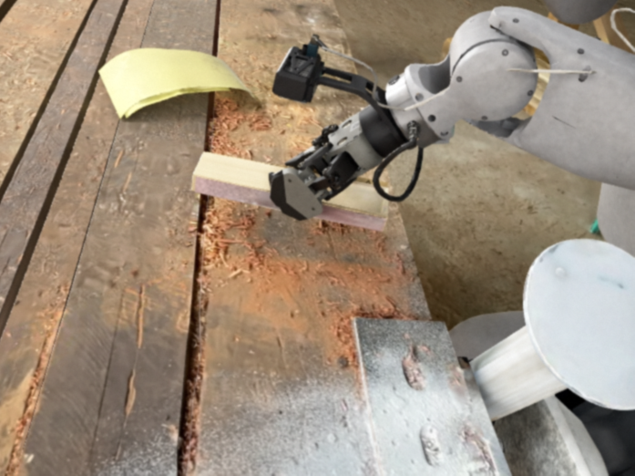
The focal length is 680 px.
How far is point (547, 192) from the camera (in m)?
2.37
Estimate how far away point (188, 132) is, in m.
0.92
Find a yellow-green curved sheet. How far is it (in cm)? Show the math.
Position in the image: (129, 71)
Edge pixels: (105, 86), (233, 71)
Span in pixels = √((233 - 105)² + (86 - 71)²) = 129 px
Actual span ≈ 18.9 cm
Distance = focal length · actual span / span in pixels = 680 · 18.9 / 129 = 99.6 cm
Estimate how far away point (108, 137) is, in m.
0.89
